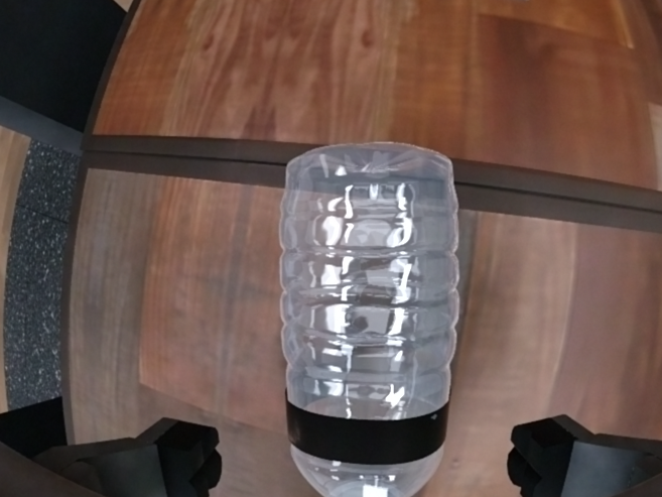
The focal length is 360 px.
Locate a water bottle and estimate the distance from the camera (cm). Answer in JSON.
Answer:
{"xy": [361, 220], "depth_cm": 9.4}

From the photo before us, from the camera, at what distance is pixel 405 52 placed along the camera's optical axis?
0.153 metres

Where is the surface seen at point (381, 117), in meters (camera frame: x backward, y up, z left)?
(-0.154, 0.060, -0.023)

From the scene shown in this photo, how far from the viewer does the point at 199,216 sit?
0.170m

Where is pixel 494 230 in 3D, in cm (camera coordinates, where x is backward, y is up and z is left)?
(-14.3, 0.7, -7.0)

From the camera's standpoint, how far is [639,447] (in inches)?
1.81

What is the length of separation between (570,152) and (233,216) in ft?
0.537

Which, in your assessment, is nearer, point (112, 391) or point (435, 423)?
point (435, 423)

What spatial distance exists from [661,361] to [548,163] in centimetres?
12.3

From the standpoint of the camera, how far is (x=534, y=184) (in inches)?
5.46

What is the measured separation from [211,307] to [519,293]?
0.142 metres

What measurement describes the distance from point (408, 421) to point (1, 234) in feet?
6.230

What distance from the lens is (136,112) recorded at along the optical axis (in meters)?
0.183

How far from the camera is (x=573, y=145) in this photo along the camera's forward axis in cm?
13.5

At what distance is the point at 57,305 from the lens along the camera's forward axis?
41.07 inches

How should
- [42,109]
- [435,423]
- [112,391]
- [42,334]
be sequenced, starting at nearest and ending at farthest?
[435,423] → [112,391] → [42,109] → [42,334]

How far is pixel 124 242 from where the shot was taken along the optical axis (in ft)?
0.588

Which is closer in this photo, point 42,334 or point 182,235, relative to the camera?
point 182,235
